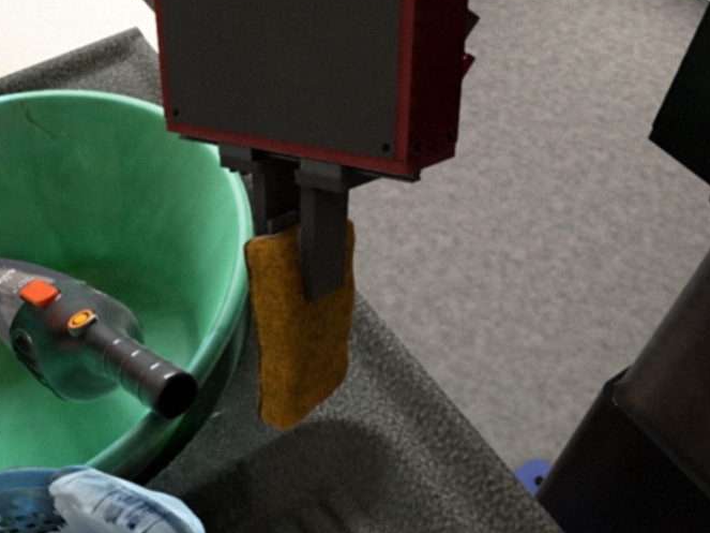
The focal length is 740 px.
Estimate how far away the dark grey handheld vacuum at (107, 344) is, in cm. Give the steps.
True span ≈ 9.3 cm
Opposite edges: (66, 400), (133, 312)
Apparent span = √((133 - 66)² + (400 - 312)²) = 111 px
Distance from the camera = focal length × true span / apparent span = 740 × 9.3 / 111 = 62.0 cm
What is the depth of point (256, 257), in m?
0.362
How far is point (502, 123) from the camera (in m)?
2.050
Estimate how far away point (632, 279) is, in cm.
174.3
